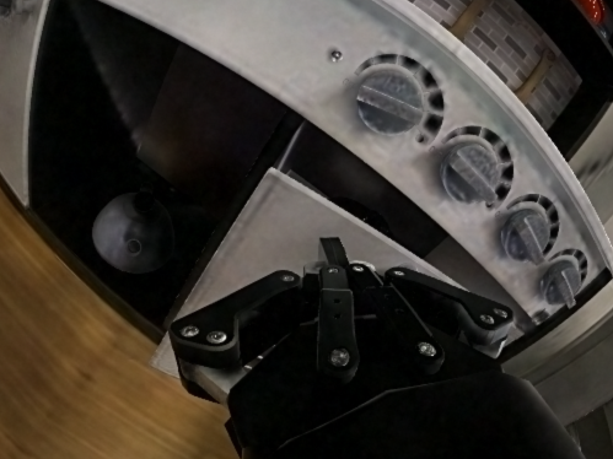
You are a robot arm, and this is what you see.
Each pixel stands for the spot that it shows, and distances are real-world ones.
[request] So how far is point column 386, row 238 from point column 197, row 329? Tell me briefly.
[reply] About 12.4 centimetres apart.
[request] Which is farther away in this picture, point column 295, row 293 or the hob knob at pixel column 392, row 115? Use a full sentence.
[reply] That would be the hob knob at pixel column 392, row 115.
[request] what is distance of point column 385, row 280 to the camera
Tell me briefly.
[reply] Somewhere near 12.3 centimetres.
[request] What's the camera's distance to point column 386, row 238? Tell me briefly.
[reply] Its depth is about 17.4 centimetres.
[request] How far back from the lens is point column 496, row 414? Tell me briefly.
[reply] It's 3.2 centimetres away.
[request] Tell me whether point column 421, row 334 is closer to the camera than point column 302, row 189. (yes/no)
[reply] Yes
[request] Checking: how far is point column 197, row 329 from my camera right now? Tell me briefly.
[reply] I'd estimate 8.2 centimetres.
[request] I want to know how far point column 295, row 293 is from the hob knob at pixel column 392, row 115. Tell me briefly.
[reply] Close to 11.9 centimetres.
